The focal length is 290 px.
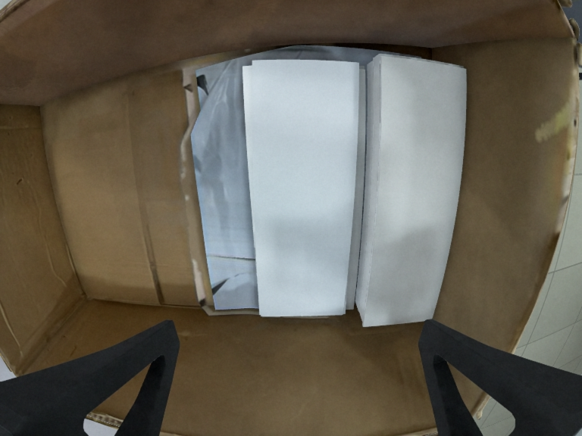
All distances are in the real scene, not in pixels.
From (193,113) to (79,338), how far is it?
32.3 centimetres

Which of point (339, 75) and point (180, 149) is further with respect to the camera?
point (180, 149)

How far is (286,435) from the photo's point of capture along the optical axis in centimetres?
21.6

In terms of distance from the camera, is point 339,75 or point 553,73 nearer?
point 553,73

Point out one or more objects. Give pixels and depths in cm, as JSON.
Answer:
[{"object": "white rectangular slab", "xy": [315, 97], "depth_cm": 24.2}]

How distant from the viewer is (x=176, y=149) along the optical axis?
0.953ft

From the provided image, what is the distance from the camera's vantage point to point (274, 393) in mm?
254

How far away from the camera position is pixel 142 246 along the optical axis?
330mm

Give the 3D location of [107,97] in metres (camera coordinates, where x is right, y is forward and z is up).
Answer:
(-0.212, 0.268, 0.140)

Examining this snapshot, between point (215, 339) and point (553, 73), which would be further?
point (215, 339)

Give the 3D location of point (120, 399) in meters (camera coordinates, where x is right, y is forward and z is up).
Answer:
(-0.186, 0.233, -0.197)

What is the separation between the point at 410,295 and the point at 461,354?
0.696 ft

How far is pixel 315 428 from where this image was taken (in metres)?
0.223

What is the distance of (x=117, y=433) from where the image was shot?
6.8 centimetres

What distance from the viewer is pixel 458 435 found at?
0.218ft

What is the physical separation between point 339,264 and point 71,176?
1.151 feet

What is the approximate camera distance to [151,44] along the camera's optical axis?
0.652ft

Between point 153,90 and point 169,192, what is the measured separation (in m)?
0.117
